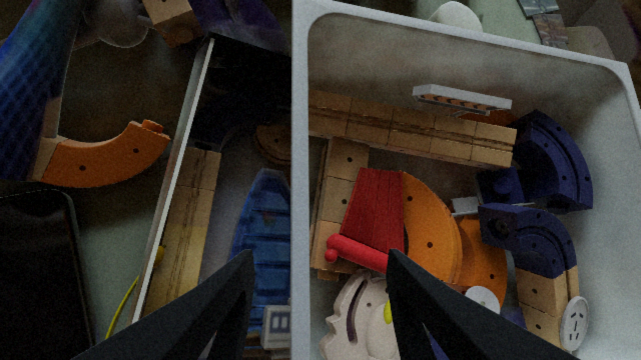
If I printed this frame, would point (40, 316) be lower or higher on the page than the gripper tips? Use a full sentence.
Point (40, 316) is lower in the frame.
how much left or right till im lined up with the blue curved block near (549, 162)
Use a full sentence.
The arm's lateral step to align the jaws with the blue curved block near (549, 162) is 20 cm right.
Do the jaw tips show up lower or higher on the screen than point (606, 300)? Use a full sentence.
The jaw tips are higher in the frame.
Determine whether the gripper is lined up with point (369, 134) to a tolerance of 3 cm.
no
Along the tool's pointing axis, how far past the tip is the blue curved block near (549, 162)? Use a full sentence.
In the gripper's forward direction, the gap from the tips to the blue curved block near (549, 162) measures 16 cm.
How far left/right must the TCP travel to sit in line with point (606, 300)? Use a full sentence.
The side-to-side move that centers the gripper on point (606, 300) is 25 cm right.
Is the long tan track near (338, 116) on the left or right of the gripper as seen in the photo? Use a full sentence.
For alignment with the long tan track near (338, 116), the direction of travel is right.
